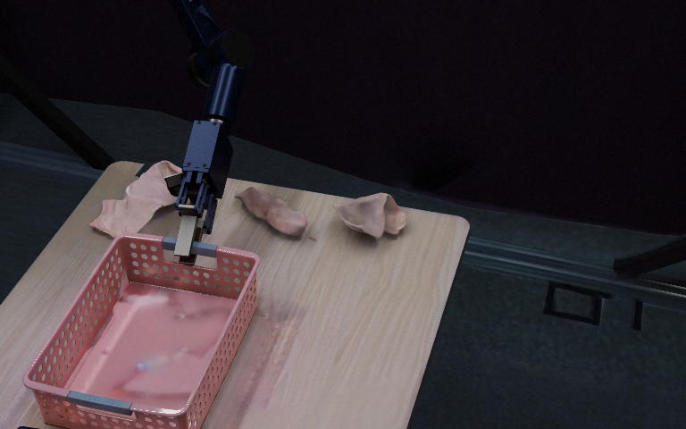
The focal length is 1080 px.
In the real scene, pixel (83, 407) and the pink basket at (147, 378) are separated by 0.1m, point to point.
In this image, the depth of the pink basket at (147, 378) is roughly 1.4m.
Comparing the pinkish-beige sock at (379, 216) with pixel (56, 124), the object at greater depth is pixel (56, 124).
Between pixel (188, 357) and pixel (129, 211), the nearer to the camera turns out to be pixel (188, 357).
Of pixel (139, 275) and pixel (133, 424), the shallower in depth is pixel (133, 424).
The 3D distance between pixel (133, 424) and the pinkish-beige sock at (379, 216) comes to 0.5m.
